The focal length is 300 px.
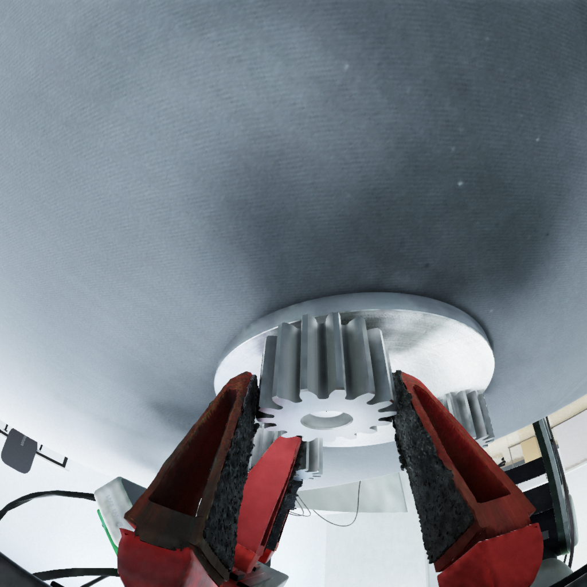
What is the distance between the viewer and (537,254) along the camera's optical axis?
0.081m

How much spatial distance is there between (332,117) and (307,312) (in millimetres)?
59

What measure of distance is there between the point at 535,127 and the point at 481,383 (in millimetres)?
115

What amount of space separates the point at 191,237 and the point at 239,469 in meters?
0.066

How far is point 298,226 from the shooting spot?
82 millimetres

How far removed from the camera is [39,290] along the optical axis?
0.353 feet

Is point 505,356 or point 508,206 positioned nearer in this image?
point 508,206

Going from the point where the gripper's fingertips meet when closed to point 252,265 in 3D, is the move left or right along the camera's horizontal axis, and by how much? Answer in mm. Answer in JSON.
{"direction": "left", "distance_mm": 23}

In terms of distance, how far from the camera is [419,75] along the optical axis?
0.051m

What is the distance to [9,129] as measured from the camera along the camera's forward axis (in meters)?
0.056

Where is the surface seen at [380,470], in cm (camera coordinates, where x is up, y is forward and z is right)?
(-18.5, 27.0, 9.1)

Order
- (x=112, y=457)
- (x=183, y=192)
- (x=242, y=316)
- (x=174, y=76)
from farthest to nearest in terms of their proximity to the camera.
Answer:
(x=112, y=457) > (x=242, y=316) > (x=183, y=192) > (x=174, y=76)

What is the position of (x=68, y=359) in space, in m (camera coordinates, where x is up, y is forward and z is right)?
(-0.041, 0.150, -0.140)

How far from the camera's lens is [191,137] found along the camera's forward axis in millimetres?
65

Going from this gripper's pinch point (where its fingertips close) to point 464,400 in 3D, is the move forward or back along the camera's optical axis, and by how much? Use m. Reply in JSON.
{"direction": "forward", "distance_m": 0.028}

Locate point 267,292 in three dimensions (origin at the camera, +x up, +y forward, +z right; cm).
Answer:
(0.0, 10.0, -0.9)

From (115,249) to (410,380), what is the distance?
0.106 m

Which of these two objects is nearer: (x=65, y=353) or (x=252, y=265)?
(x=252, y=265)

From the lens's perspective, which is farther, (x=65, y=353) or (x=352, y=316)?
(x=65, y=353)

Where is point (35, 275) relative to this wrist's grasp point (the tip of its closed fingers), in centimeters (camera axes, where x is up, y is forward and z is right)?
(4.3, 0.5, -12.5)

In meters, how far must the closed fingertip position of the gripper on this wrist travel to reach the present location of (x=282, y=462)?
0.058

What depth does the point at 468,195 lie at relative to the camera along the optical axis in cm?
7.1

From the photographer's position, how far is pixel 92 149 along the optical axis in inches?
2.58

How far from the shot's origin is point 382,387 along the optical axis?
78 mm

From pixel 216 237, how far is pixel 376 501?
1.933 metres

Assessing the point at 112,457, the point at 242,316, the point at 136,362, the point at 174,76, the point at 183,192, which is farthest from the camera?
the point at 112,457

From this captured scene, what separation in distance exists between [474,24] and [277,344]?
99mm
